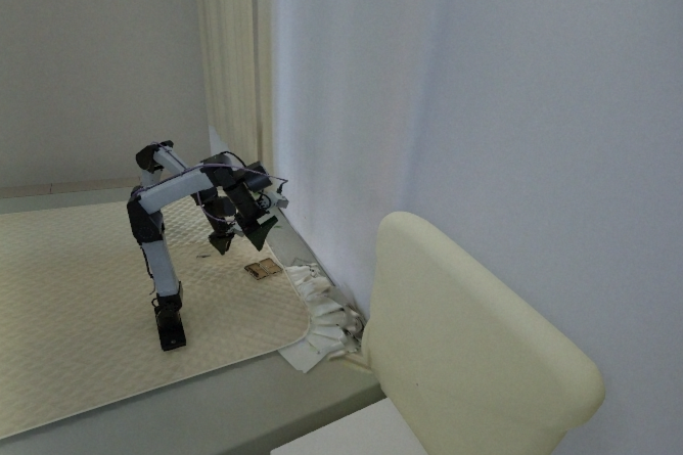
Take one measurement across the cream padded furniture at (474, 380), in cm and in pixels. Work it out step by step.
Actual size ≈ 56.9 cm
Opposite edges: (374, 284), (550, 453)
Size in pixels = √((550 - 374)² + (453 - 284)²) = 244 px
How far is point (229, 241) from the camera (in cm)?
149.4
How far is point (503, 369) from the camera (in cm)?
72.3
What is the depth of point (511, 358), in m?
0.704
